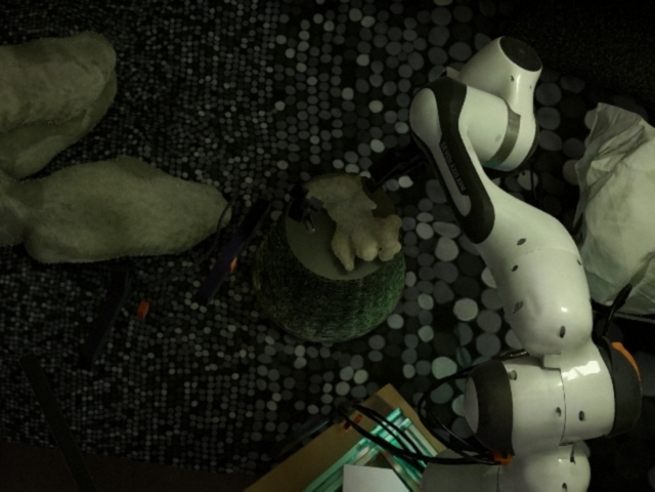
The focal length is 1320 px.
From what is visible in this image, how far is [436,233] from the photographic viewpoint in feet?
8.17

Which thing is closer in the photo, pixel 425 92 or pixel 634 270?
pixel 425 92

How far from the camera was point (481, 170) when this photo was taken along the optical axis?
1.68 meters

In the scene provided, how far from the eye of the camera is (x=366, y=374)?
2411mm

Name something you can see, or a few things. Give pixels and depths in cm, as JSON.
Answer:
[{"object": "white teddy bear", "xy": [364, 242], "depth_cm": 210.8}]

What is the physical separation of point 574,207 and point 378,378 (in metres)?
0.52

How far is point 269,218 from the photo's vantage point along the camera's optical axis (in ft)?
8.11

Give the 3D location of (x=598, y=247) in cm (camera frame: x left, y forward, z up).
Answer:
(-43.2, 211.4, -0.2)

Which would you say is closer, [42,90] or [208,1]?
[42,90]

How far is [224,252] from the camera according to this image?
6.352 feet

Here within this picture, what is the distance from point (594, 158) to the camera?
7.200 ft

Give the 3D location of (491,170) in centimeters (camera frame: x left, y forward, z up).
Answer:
(-24.0, 193.3, 11.0)

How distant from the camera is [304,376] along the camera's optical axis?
2.40 m

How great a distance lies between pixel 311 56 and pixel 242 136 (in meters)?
0.24

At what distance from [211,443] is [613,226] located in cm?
86.0

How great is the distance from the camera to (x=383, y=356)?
2.42 m

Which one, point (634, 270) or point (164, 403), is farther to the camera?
point (164, 403)

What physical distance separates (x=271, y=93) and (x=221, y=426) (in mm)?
654
